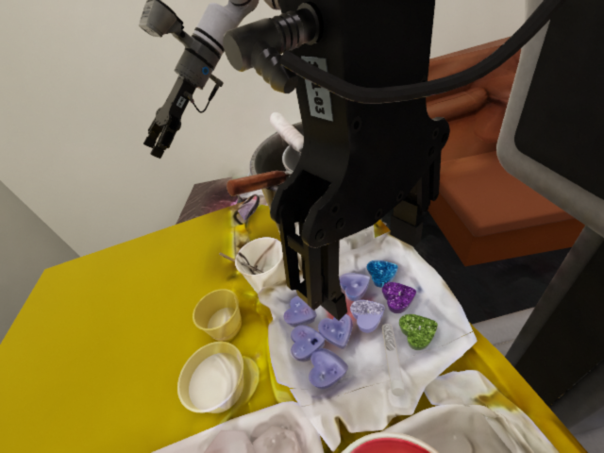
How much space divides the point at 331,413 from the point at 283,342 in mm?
90

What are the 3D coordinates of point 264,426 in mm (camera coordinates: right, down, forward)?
(-35, 185, 267)

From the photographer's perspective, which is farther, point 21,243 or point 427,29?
point 21,243

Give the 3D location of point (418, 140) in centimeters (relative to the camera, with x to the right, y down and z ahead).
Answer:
(4.8, -3.6, 11.9)

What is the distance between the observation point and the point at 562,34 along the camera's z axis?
21.3 cm

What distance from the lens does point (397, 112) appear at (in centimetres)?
10.1

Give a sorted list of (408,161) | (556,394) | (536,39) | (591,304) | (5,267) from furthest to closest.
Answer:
1. (5,267)
2. (556,394)
3. (591,304)
4. (536,39)
5. (408,161)

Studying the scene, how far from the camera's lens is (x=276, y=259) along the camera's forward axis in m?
0.408

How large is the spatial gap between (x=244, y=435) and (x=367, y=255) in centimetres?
23.7

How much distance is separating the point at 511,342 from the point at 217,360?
89.3 centimetres

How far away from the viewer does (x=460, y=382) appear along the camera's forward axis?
0.266 meters

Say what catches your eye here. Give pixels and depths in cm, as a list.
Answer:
- white cup [262, 251]: 40.3 cm
- purple glitter heart candle [394, 297]: 33.2 cm
- lilac heart [336, 335]: 31.3 cm
- crumpled tissue [473, 381]: 26.1 cm

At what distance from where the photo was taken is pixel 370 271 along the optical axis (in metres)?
0.365

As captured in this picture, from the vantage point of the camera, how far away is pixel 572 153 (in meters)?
0.230

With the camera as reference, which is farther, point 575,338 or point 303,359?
point 575,338

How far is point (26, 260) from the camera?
1465 millimetres

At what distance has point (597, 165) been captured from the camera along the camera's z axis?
0.701 feet

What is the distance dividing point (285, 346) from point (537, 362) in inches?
23.79
